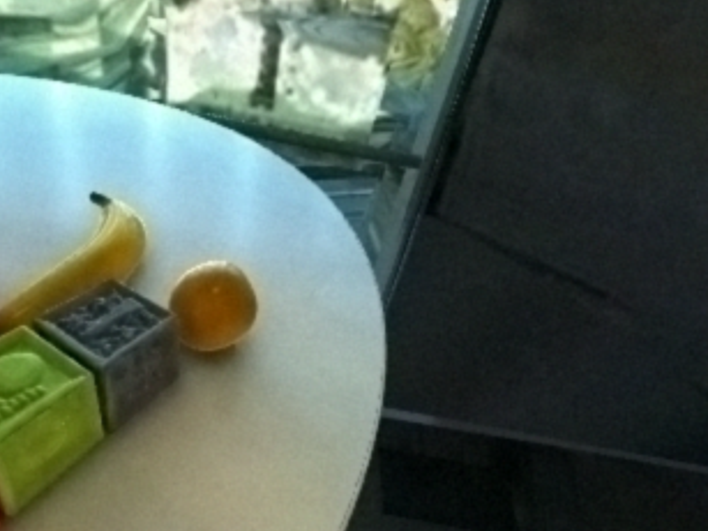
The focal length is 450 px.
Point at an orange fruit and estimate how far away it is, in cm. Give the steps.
Location: (206, 289)
Endpoints: (198, 265), (228, 345)
Apparent size = sqrt((228 - 198)^2 + (345 - 265)^2) = 85 px
True size ≈ 5.6 cm
Depth = focal length * true size / apparent size = 450 * 5.6 / 85 = 29.6 cm
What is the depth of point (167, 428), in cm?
25.9
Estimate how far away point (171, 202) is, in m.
0.468
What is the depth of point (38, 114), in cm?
59.9
